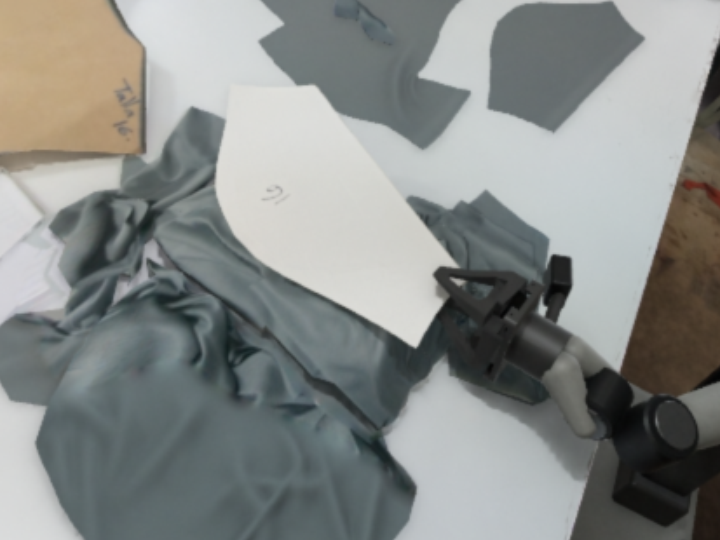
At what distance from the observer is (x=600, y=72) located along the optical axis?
1284mm

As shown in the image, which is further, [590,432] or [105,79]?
[105,79]

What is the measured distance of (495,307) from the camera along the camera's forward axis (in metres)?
0.800

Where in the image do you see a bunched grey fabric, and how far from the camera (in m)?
(276, 479), 0.744 m

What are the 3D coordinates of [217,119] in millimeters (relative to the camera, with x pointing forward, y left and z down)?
(1015, 169, -180)

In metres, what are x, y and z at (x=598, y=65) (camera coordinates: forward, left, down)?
(1.296, -0.377, -0.323)

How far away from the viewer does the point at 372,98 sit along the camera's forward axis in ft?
3.651

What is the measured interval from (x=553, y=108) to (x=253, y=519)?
0.750m

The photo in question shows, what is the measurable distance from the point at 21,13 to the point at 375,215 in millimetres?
454

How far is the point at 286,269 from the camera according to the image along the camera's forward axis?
856mm

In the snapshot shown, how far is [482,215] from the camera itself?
103.9 cm

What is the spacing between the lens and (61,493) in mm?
714

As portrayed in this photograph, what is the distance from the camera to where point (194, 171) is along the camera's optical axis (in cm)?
95.2

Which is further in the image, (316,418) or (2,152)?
(2,152)

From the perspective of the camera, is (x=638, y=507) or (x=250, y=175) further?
(x=638, y=507)

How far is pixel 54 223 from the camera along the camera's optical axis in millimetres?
870

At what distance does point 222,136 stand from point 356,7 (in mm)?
343

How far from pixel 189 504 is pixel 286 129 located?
0.448m
